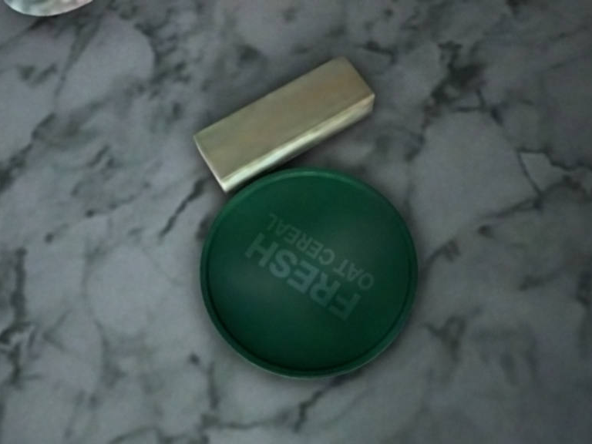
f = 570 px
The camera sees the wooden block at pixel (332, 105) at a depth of twenty-three centimetres.
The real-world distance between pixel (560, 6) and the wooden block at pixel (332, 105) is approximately twelve centimetres.
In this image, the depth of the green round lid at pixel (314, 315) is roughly twenty-one centimetres.
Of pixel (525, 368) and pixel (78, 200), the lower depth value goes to pixel (525, 368).
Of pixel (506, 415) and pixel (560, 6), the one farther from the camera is pixel (560, 6).
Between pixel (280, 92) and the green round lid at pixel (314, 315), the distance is nine centimetres.
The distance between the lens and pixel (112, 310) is twenty-two centimetres.
